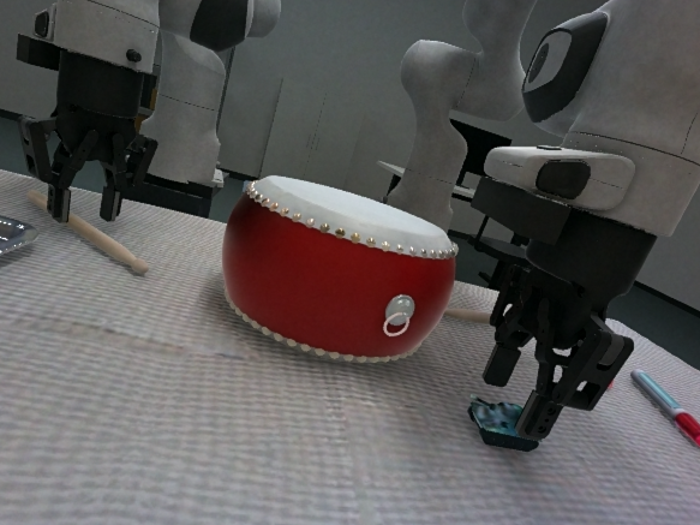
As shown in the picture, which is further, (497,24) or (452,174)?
(452,174)

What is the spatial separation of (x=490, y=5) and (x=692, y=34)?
1.824 feet

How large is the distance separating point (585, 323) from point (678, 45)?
174 millimetres

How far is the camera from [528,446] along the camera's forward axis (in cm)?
35.8

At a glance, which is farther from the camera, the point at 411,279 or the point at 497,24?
the point at 497,24

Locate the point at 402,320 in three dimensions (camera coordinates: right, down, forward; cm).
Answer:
(4.5, 4.9, 37.8)

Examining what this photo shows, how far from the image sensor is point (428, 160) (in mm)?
879

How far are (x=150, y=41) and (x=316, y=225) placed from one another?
269mm

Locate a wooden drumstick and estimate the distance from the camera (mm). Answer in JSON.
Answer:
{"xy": [111, 250], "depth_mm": 465}

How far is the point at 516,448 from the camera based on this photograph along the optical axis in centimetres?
35.8

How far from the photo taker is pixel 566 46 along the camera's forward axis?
32.7cm

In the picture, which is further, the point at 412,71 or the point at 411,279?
the point at 412,71

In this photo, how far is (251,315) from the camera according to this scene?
1.315ft

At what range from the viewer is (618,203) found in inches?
10.92

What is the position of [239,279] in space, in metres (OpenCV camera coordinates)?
(-0.098, 0.015, 0.395)

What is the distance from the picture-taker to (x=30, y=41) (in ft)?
1.44

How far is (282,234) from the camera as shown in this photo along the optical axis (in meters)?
0.37

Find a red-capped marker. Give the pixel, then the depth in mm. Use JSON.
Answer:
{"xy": [639, 376], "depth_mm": 579}

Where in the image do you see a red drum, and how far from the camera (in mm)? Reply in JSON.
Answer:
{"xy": [359, 302], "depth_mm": 364}

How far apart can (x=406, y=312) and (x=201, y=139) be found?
622 mm
